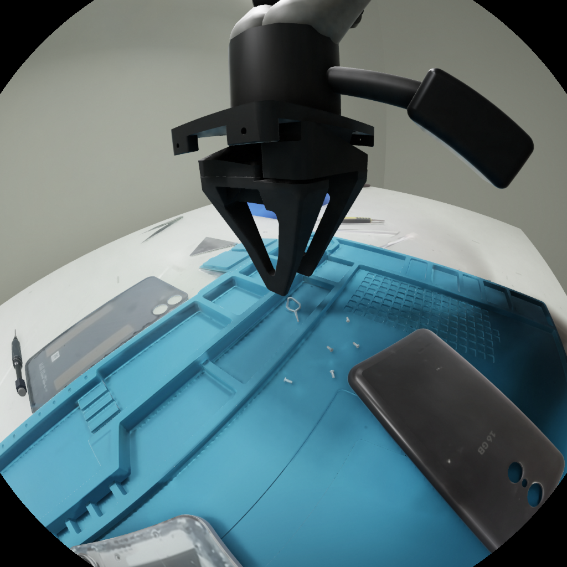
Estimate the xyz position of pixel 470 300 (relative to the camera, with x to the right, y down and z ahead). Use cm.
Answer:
(16.0, 1.4, 15.5)

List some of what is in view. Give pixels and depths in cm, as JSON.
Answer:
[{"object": "dark phone back cover", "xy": [437, 437], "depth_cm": 7.3}]

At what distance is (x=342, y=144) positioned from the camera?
0.096 m

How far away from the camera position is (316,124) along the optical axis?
7.1cm

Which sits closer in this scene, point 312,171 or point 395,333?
point 312,171

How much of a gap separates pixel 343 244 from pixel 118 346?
24.1 cm

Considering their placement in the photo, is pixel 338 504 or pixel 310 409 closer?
pixel 338 504

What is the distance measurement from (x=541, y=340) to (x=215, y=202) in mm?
267

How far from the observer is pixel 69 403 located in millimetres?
85

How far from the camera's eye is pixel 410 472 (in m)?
0.067

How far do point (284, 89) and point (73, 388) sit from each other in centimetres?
19.0

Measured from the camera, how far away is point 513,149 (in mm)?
37

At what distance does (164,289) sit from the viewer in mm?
197

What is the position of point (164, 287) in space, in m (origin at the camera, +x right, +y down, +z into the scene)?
(-0.111, 0.004, 0.200)

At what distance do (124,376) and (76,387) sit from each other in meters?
0.034

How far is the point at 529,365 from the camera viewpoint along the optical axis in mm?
93

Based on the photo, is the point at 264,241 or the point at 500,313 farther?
the point at 264,241

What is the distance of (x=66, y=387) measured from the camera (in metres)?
0.090
